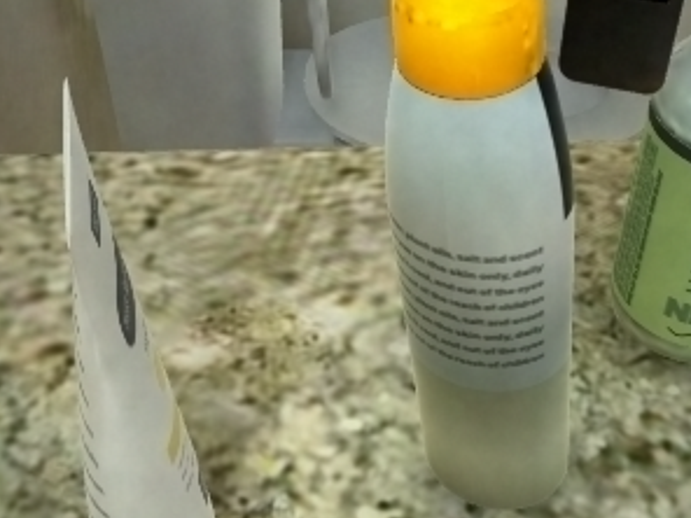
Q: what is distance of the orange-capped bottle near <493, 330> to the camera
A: 26.2 cm
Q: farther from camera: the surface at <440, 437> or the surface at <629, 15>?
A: the surface at <440, 437>
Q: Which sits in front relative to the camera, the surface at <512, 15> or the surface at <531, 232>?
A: the surface at <512, 15>
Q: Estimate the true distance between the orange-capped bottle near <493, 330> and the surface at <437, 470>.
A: 8.9 cm
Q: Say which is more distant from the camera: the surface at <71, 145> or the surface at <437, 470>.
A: the surface at <437, 470>
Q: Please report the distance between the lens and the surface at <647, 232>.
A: 34.6 cm
